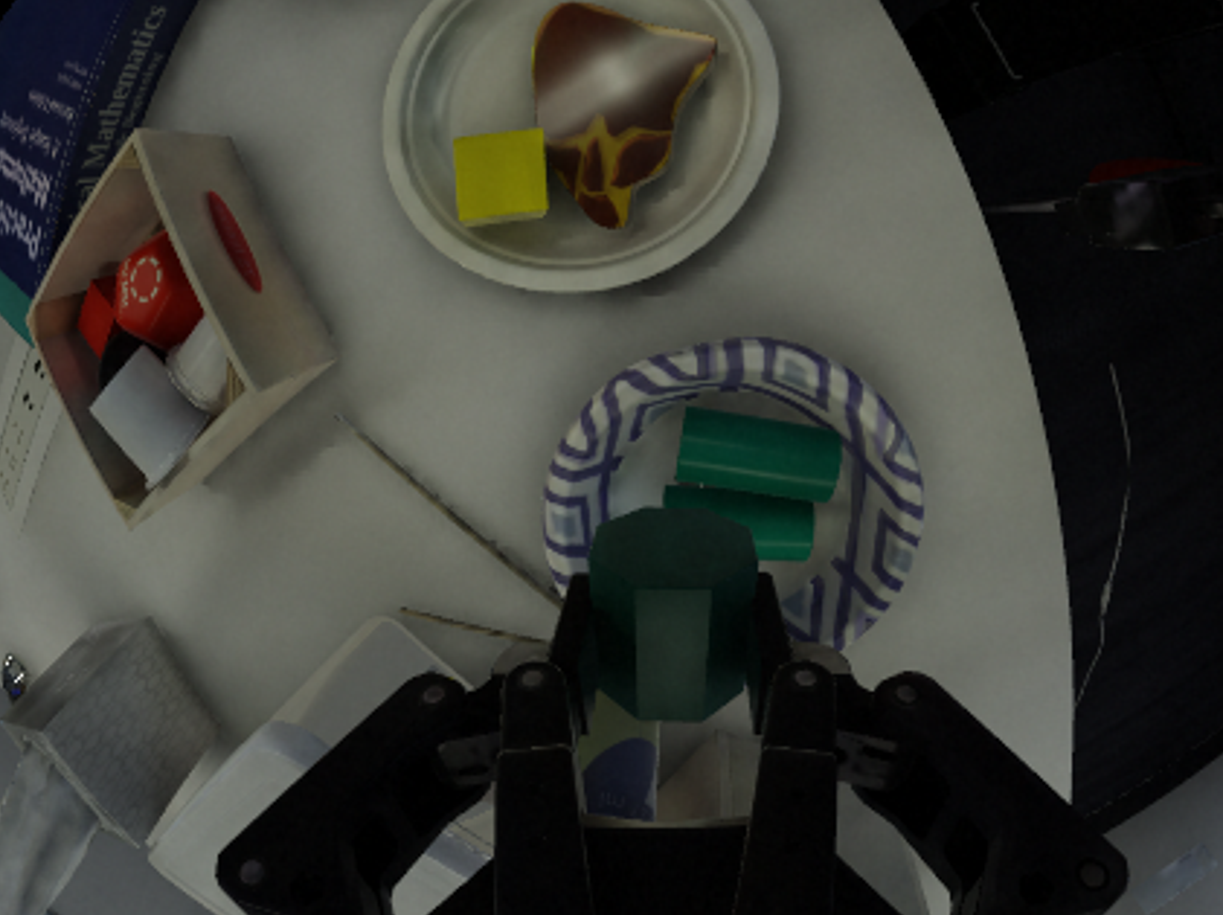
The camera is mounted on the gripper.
The maximum extent of the dark green block at <689, 663> is roughly 52 mm.
The maximum extent of the green block at <745, 466> is roughly 59 mm.
From where the picture was taken, the green block at <745, 466> is about 208 mm away.
A gripper closing on the dark green block at <689, 663> needs an opening of about 36 mm.
A grasp on the green block at <745, 466> requires a jaw opening of about 28 mm.
The distance between the lens and the wooden box at <233, 297> is 162 mm.
